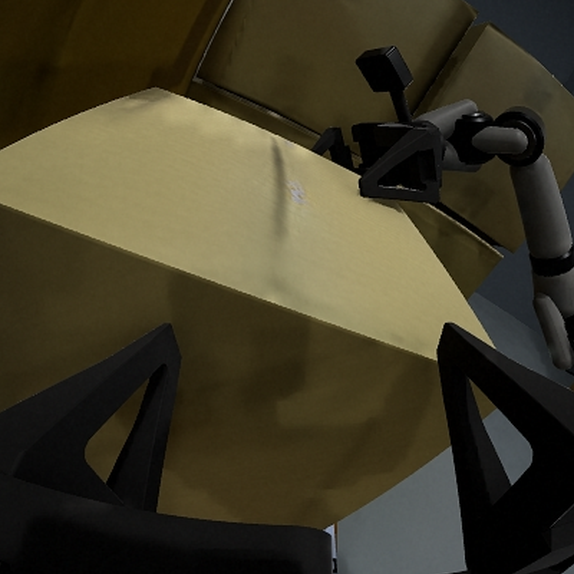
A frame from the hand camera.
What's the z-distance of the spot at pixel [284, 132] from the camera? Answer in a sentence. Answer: The distance between the lens and the spot at pixel [284, 132] is 449 millimetres.
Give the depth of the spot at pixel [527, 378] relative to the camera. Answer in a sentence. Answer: The spot at pixel [527, 378] sits 70 millimetres from the camera.
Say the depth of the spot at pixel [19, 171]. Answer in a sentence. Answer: The distance from the camera to the spot at pixel [19, 171] is 102 millimetres.
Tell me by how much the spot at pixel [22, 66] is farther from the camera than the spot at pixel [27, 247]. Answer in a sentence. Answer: Relative to the camera, the spot at pixel [22, 66] is deeper than the spot at pixel [27, 247] by 44 millimetres.
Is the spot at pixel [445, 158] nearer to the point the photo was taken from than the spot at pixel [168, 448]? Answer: nope
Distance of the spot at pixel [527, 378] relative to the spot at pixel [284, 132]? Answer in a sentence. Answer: The direct distance between the spot at pixel [284, 132] and the spot at pixel [527, 378] works out to 442 millimetres.
